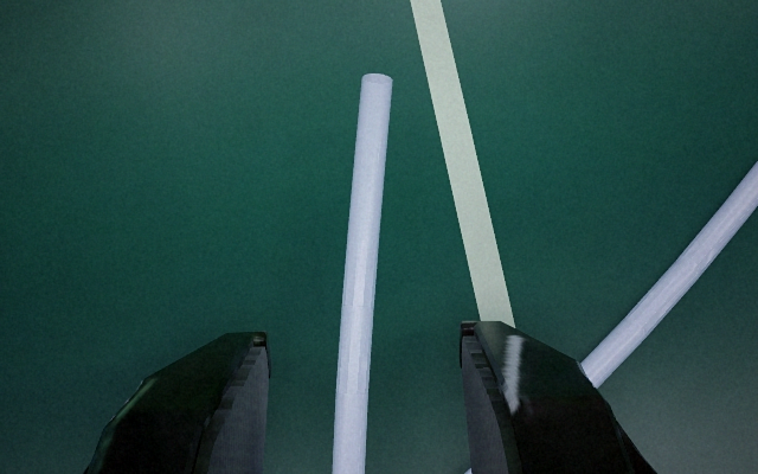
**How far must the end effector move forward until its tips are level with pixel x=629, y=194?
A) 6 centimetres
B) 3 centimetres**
B

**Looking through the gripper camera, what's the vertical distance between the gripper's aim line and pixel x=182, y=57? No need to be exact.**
2 centimetres up

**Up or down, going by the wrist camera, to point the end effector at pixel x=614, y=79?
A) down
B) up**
B

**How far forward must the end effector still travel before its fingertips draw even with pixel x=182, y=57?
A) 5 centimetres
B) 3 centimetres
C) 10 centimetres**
A

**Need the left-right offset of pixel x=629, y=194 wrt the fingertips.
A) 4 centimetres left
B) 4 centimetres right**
B

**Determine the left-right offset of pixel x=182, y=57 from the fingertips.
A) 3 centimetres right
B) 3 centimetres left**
B

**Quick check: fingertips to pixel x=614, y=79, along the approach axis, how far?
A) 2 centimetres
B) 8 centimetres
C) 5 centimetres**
C

